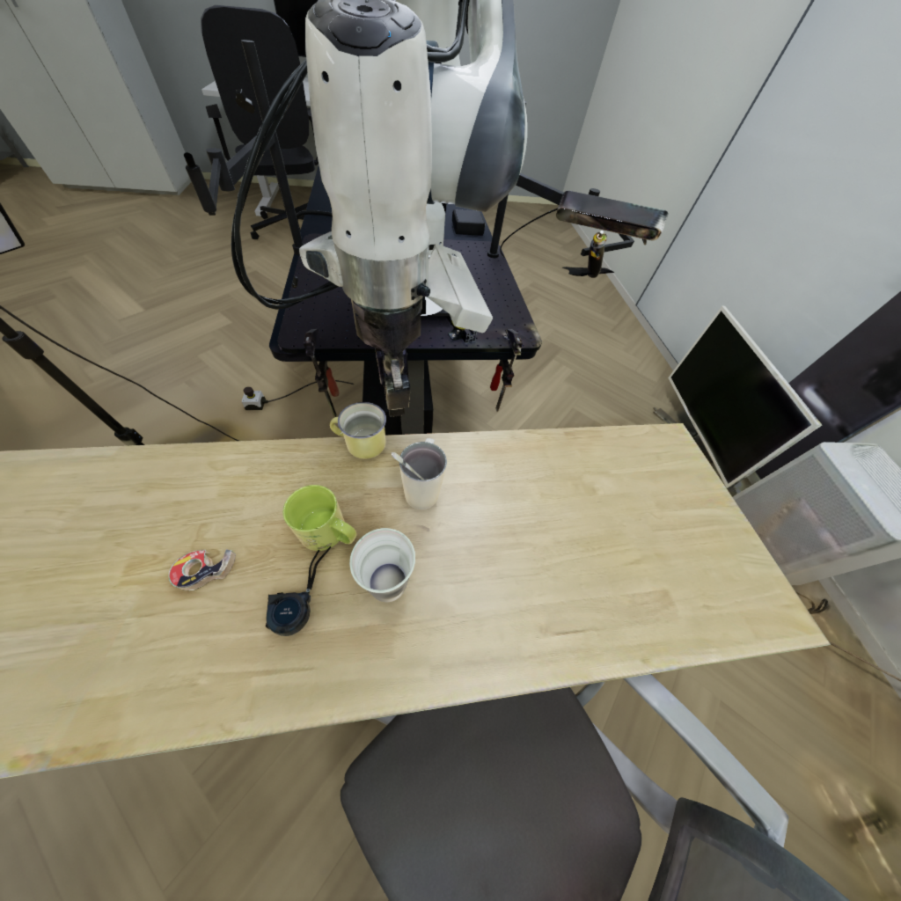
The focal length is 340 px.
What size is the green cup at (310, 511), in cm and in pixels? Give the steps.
Physical span ≈ 12.2 cm
Opposite edges: (298, 489), (332, 547)
Span in pixels = √((332 - 298)² + (547 - 489)²) = 67 px
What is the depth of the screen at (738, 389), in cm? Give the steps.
Physical span ≈ 44.0 cm
Opposite edges: (691, 422), (773, 365)
Span in pixels = √((773 - 691)² + (422 - 365)²) = 100 px
Distance = focal length × physical span / span in pixels = 340 × 44.0 / 100 = 149.6 cm
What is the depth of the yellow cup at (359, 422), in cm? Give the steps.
Physical span ≈ 12.0 cm
Opposite edges: (346, 406), (382, 451)
Span in pixels = √((382 - 346)² + (451 - 406)²) = 58 px
Distance = focal length × physical span / span in pixels = 340 × 12.0 / 58 = 70.3 cm
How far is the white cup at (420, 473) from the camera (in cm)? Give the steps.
Physical span ≈ 7.8 cm
Opposite edges: (401, 477), (445, 470)
Span in pixels = √((445 - 401)² + (477 - 470)²) = 45 px
Distance = focal length × physical span / span in pixels = 340 × 7.8 / 45 = 58.9 cm
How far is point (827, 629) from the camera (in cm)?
128.4
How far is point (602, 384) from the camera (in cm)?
198.0
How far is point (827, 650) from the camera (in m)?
1.240
